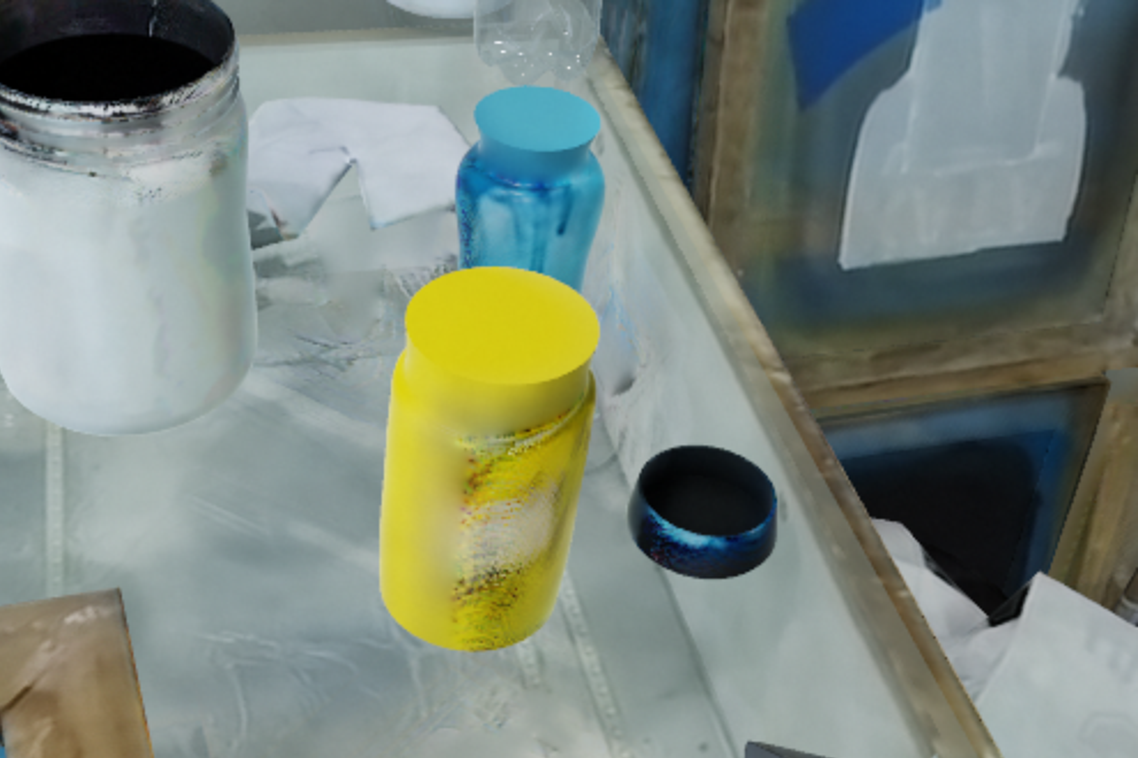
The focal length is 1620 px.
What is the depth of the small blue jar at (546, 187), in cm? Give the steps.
Actual size: about 5.4 cm
Endpoints: (457, 169), (604, 199)
Size in the image = sqrt((604 - 457)^2 + (199 - 169)^2) = 150 px
Depth = focal length * actual size / size in the image = 1620 * 5.4 / 150 = 58.3 cm
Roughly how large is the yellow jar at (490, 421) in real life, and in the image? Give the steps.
Actual size: about 11.8 cm
Endpoints: (468, 651), (505, 266)
Size in the image = sqrt((505 - 468)^2 + (651 - 266)^2) = 387 px
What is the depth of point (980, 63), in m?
1.06
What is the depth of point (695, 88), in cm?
107.8
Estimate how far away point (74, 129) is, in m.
0.48
